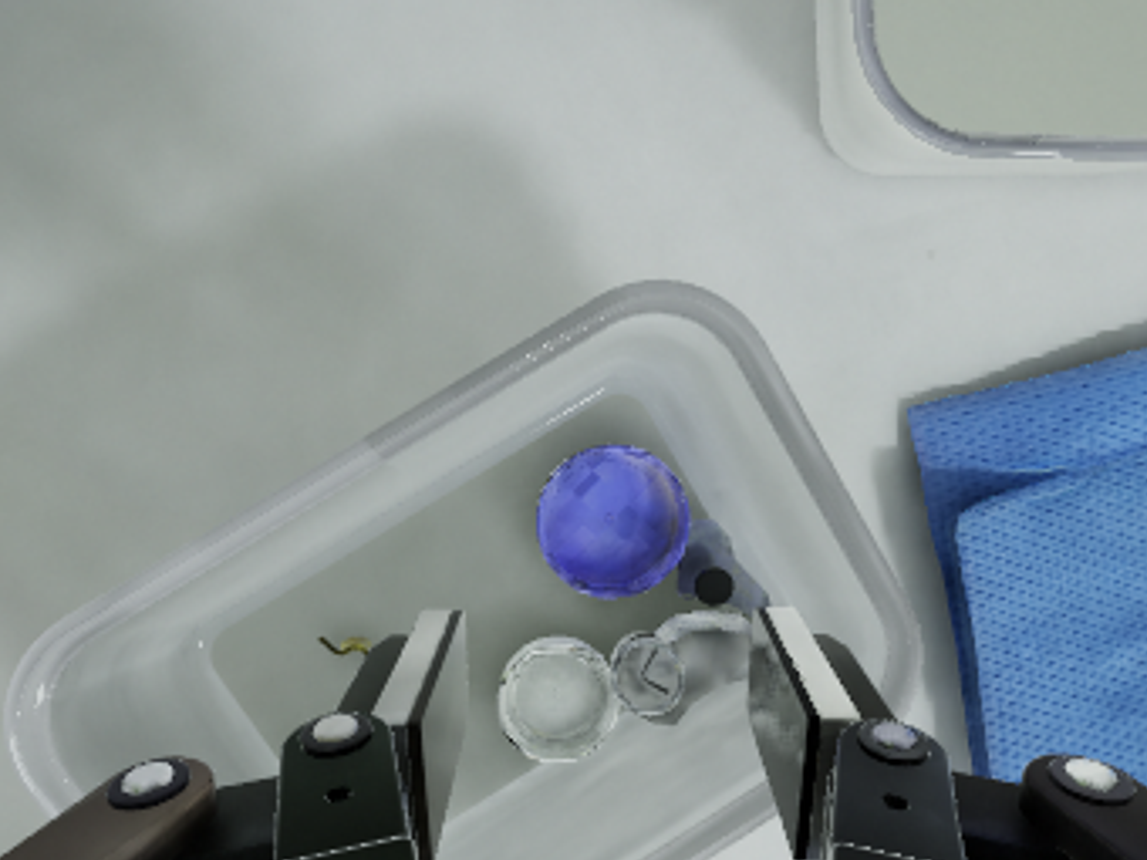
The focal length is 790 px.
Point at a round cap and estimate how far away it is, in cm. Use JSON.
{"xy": [575, 713], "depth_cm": 21.8}
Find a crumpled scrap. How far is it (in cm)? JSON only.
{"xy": [710, 649], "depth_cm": 21.1}
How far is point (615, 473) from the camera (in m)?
0.212
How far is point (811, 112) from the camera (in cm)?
21.3
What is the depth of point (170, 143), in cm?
19.7
